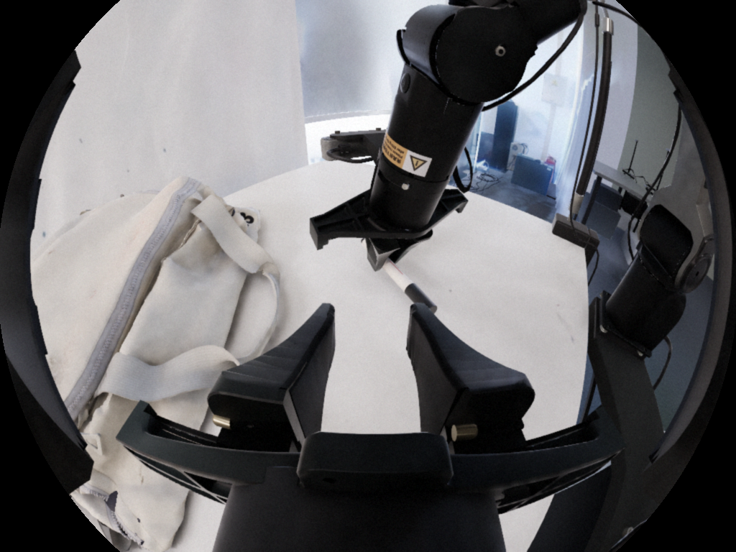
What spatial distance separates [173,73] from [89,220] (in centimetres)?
37.6

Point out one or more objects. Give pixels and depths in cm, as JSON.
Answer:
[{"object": "white marker", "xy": [389, 264], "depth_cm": 27.4}]

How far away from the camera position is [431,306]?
0.23m

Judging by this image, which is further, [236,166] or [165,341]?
[236,166]

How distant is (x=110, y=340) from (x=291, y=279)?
0.721ft

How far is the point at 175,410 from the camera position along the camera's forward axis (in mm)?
146

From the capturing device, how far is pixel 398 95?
13.6 centimetres

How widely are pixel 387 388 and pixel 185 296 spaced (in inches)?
8.18

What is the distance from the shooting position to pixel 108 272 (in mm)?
164

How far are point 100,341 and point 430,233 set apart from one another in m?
0.32

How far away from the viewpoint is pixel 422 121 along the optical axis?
12.9cm

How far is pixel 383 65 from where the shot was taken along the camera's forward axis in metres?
1.13

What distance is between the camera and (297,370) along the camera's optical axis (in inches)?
2.59

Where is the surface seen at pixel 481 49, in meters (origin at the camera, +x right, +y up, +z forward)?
(0.056, 0.112, 0.082)

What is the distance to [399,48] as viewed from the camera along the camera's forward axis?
0.392ft

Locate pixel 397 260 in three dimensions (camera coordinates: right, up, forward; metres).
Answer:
(0.033, 0.017, 0.283)

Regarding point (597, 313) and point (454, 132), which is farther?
point (597, 313)

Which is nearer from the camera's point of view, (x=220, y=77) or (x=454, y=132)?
(x=454, y=132)
